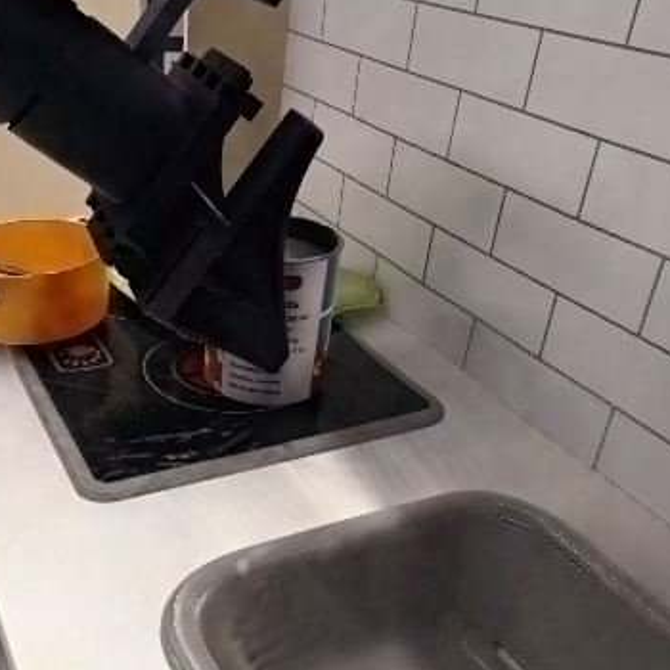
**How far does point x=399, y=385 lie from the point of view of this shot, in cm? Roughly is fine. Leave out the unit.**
45

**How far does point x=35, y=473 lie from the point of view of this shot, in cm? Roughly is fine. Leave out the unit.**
34

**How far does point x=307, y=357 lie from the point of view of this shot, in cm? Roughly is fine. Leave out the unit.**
40

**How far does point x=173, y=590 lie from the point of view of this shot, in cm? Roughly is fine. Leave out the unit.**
29

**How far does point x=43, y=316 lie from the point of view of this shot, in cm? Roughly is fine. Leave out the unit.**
42

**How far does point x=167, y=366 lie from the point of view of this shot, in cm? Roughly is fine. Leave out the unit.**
43

